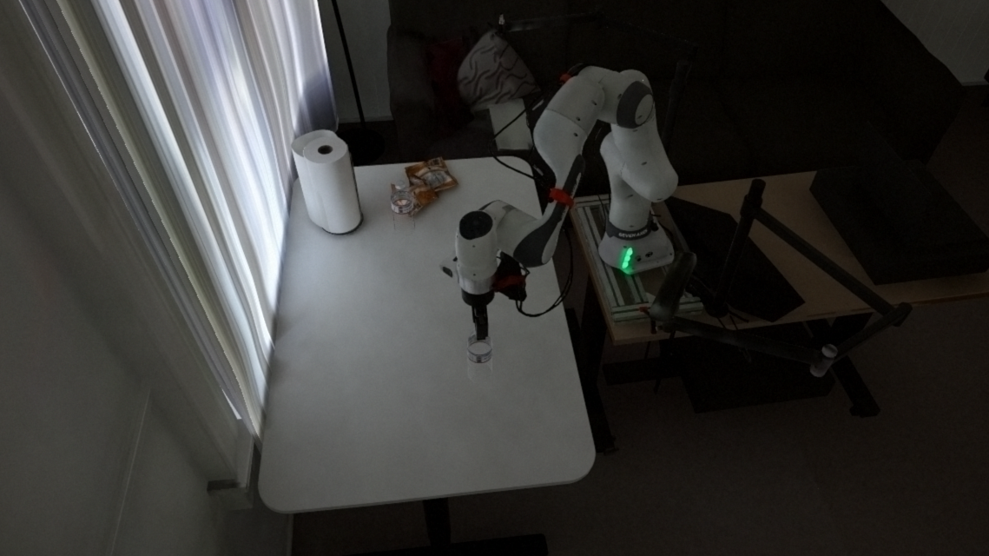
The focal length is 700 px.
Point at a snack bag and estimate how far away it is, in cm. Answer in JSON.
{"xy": [434, 173], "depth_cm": 231.4}
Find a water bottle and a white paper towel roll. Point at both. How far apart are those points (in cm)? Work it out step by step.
Water bottle: at (403, 204), depth ≈ 206.0 cm
White paper towel roll: at (315, 178), depth ≈ 200.2 cm
Difference in the image plane ≈ 25.2 cm
Depth difference = 206.0 - 200.2 = 5.8 cm
Total distance = √(difference in the image plane² + depth difference²) = √(25.2² + 5.8²) = 25.9 cm
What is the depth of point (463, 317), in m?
1.958
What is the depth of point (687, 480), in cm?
243.4
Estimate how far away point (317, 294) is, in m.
2.009
